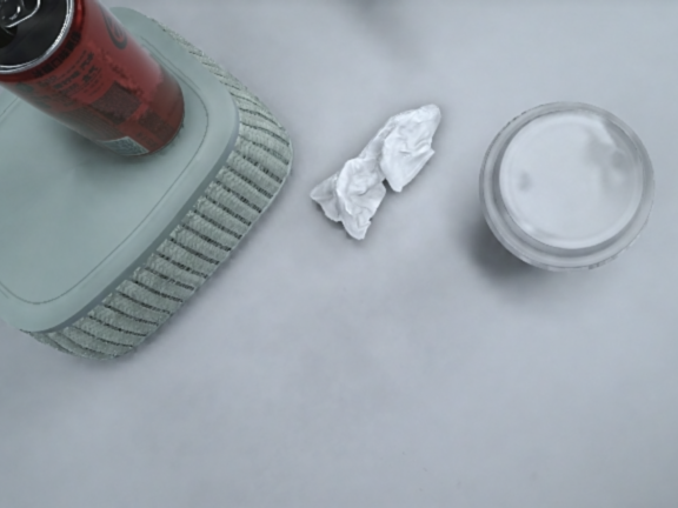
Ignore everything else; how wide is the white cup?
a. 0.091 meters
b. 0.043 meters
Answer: a. 0.091 meters
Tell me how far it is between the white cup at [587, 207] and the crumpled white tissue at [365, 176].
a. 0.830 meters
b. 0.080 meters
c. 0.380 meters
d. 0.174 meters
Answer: d. 0.174 meters
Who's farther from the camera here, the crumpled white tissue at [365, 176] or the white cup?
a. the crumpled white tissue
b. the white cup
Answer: a. the crumpled white tissue
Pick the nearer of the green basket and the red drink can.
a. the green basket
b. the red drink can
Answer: b. the red drink can
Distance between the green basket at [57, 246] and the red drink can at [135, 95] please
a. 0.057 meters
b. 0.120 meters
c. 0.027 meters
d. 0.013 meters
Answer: b. 0.120 meters
